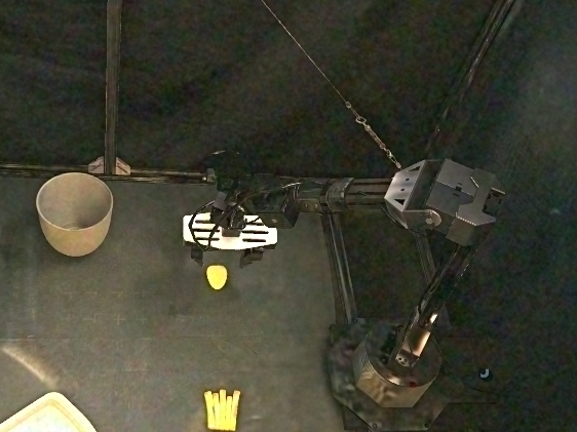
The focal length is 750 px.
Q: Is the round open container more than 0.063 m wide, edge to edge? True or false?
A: True.
